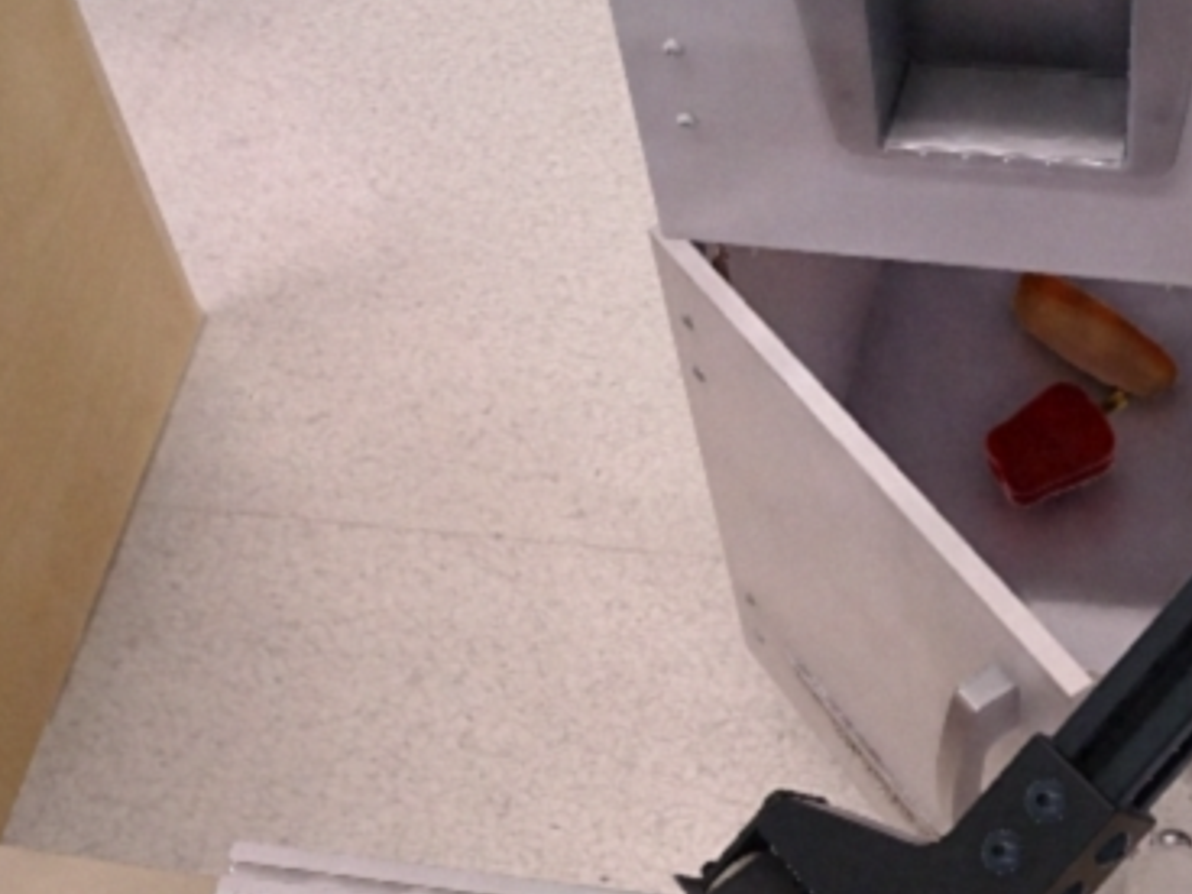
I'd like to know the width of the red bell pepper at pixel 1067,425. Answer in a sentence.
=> A grasp on the red bell pepper at pixel 1067,425 requires a jaw opening of about 63 millimetres.
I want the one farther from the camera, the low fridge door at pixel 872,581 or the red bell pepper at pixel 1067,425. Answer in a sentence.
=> Checking the low fridge door at pixel 872,581 against the red bell pepper at pixel 1067,425, the farther from the camera turns out to be the red bell pepper.
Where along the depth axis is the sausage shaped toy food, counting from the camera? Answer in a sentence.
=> The range from the camera to the sausage shaped toy food is 1003 millimetres.
